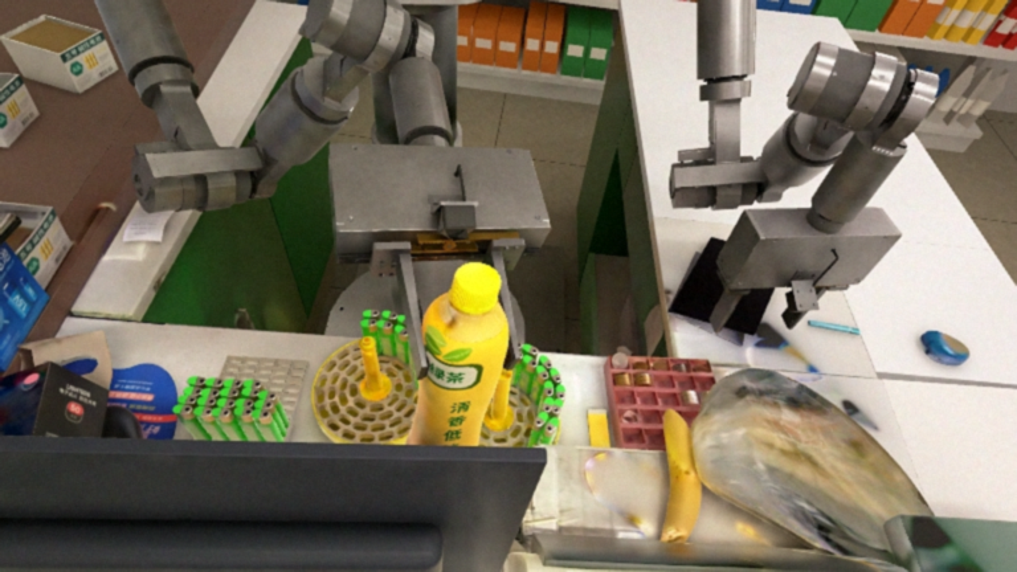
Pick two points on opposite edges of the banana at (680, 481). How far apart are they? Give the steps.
Real size ≈ 13.7 cm
Endpoints: (679, 542), (683, 419)
Size in the image = √((683 − 679)² + (542 − 419)²) = 123 px
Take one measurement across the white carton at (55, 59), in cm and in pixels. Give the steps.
Real size ≈ 12.3 cm
Endpoints: (49, 84), (67, 21)
Size in the image = √((67 − 49)² + (84 − 21)²) = 66 px
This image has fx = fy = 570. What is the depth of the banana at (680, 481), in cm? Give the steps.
Distance = focal length × real size / size in the image = 570 × 13.7 / 123 = 63.5 cm
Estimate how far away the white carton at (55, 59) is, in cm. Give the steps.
Distance = focal length × real size / size in the image = 570 × 12.3 / 66 = 106.2 cm
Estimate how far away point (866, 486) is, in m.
0.636
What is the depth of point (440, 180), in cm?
44.8
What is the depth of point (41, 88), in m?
1.045
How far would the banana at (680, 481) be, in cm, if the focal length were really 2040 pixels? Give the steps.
Distance = focal length × real size / size in the image = 2040 × 13.7 / 123 = 227.2 cm
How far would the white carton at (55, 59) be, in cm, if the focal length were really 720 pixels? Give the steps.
Distance = focal length × real size / size in the image = 720 × 12.3 / 66 = 134.2 cm
